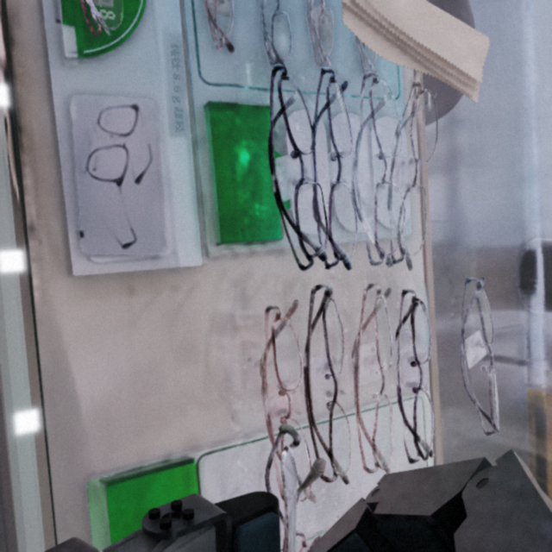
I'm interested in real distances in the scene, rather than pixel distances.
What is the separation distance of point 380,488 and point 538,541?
0.289 feet

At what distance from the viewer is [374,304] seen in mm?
344

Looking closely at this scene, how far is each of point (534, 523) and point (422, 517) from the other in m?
0.043

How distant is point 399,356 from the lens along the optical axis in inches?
14.20

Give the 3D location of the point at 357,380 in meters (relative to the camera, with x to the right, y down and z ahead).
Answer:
(0.060, 0.078, 0.347)

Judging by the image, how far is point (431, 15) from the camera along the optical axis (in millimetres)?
364

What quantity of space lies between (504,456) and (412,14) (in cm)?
33.9

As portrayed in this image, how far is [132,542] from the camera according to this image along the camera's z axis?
5.78 inches

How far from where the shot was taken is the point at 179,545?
0.476 ft

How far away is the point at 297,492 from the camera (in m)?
0.191

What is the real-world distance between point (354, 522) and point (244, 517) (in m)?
0.039

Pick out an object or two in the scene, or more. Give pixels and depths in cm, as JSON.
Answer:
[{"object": "beige cleaning cloth", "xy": [447, 37], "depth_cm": 36.8}, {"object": "black folded eyeglasses", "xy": [410, 378], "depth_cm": 37.2}, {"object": "black frame eyeglasses", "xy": [303, 188], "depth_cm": 30.7}]

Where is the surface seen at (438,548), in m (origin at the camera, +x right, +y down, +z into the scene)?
(0.044, 0.074, 0.128)

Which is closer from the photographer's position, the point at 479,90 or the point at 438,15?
the point at 438,15

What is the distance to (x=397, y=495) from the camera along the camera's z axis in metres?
0.155

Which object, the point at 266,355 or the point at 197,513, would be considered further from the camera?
the point at 266,355

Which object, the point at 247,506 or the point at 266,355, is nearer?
the point at 247,506

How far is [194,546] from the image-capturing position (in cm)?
14.8
